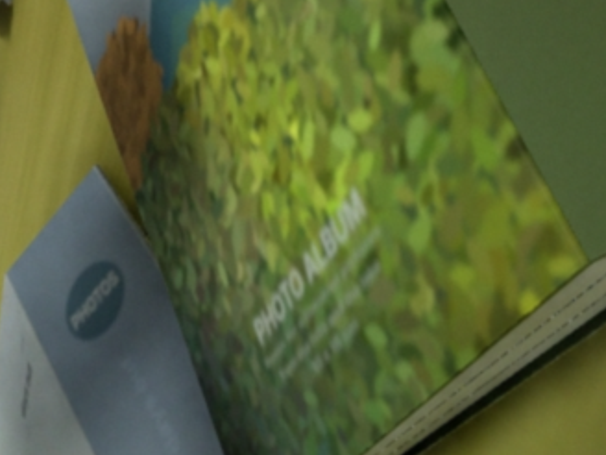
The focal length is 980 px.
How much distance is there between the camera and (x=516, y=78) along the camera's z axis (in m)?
0.144

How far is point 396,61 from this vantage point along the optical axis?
16.4 centimetres

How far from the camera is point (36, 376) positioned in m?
0.330

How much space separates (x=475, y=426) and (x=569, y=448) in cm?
2.4

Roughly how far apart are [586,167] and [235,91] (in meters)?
0.098

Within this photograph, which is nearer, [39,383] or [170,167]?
[170,167]

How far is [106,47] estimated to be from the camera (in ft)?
0.916

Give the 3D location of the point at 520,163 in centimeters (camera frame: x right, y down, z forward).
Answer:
(3.1, -0.9, 14.1)

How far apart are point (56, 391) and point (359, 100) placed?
0.596ft

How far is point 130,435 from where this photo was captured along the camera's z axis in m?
0.287

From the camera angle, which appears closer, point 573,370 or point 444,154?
point 444,154

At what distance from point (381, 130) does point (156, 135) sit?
0.329 feet

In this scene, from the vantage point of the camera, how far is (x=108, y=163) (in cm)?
33.5

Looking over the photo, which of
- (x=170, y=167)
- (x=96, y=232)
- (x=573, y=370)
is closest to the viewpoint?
(x=573, y=370)

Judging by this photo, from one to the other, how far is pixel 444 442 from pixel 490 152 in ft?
0.271

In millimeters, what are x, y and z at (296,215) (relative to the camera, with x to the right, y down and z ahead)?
(-1, -2, 198)

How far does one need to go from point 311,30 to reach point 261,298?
0.062 meters

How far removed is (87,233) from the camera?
32.8 cm

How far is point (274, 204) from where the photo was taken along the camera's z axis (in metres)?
0.206

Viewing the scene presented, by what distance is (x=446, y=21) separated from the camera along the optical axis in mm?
152

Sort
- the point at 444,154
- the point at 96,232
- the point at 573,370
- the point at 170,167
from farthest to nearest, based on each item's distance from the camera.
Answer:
the point at 96,232, the point at 170,167, the point at 573,370, the point at 444,154

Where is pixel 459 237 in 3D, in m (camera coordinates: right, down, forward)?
(0.025, 0.002, 0.155)
